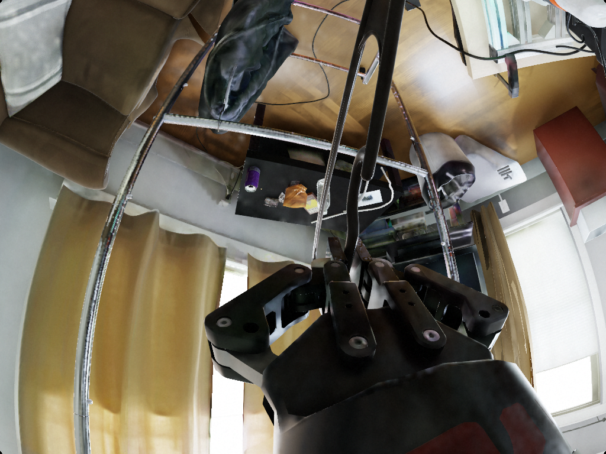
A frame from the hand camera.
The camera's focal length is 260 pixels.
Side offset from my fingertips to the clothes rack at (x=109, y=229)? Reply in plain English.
It's 33.9 cm to the left.
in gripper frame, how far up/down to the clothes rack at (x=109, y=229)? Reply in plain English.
You'd move 4.6 cm down.
